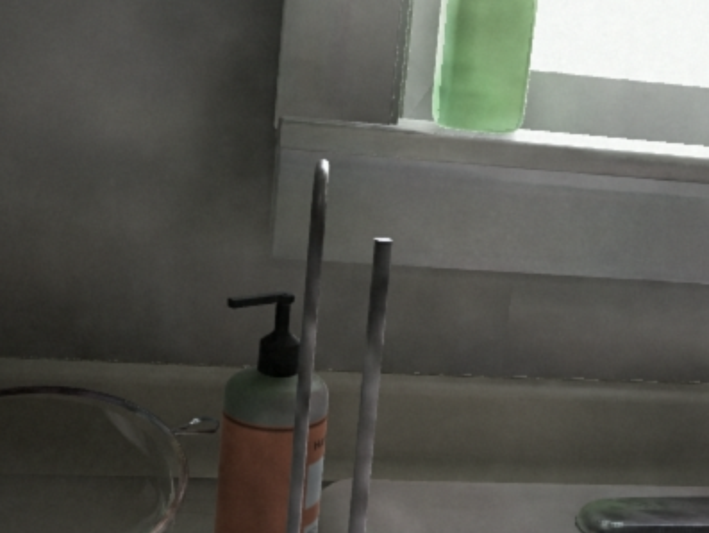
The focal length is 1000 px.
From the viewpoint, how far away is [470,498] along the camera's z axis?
2.435 ft

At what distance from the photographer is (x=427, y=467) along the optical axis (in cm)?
80.3

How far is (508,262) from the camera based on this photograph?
2.539 ft

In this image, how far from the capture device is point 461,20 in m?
0.736

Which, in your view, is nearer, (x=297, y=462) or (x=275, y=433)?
(x=297, y=462)

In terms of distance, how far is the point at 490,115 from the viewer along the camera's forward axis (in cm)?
75.0

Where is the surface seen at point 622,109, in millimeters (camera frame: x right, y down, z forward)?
(232, -135, 845)

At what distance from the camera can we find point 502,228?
2.516 feet

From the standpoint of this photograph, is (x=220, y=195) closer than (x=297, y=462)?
No

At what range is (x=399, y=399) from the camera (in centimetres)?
79.3

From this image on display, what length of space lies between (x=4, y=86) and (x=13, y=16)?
5.0cm

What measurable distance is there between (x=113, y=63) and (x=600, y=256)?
39.9 cm

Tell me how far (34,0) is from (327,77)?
0.694 feet

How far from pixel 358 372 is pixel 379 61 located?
0.815ft

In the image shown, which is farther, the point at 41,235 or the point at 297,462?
the point at 41,235

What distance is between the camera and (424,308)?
2.635 ft

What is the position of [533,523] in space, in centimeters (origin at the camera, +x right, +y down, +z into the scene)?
(12.9, 18.5, 71.5)
